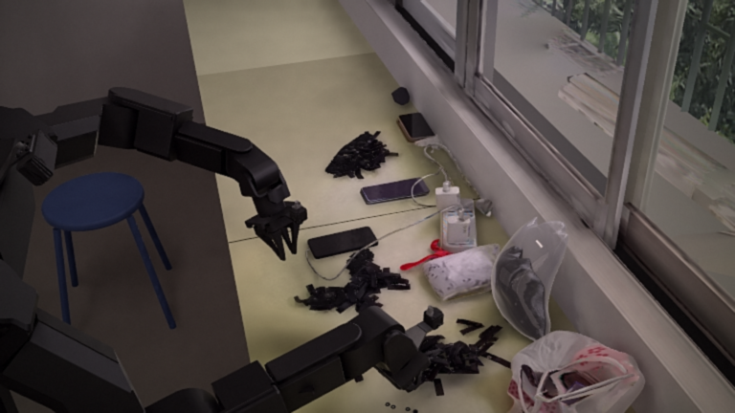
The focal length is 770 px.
Where along the depth axis is the white packet @ (452, 275), counting from the camera?
5.1 feet.

Where along the depth axis is the black smartphone @ (330, 243), counting from the camera?
5.6 feet.

Where along the depth axis is the white charger @ (460, 235), counting from the camera?
5.4 feet.

Where along the depth axis is the spot at (146, 357), counting from the camera?
8.2 feet.

Where along the depth axis is the red ribbon @ (441, 253), counting from the camera?
5.4 feet.

Where along the depth axis is the spot at (367, 100), counting from the camera?
7.7 feet.

What's the z-distance of the spot at (246, 136) from the camera?
7.1 feet.

